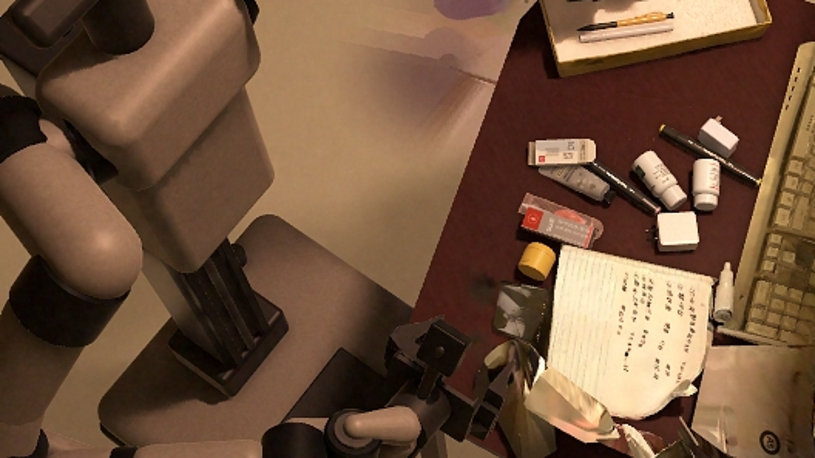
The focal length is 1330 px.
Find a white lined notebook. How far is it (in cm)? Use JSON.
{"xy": [666, 313], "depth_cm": 166.0}
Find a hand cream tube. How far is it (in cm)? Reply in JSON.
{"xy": [584, 178], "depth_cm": 172.5}
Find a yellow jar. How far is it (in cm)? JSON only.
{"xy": [541, 266], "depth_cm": 165.9}
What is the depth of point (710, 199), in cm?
170.3
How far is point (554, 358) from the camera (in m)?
1.638
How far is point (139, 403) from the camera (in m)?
2.241
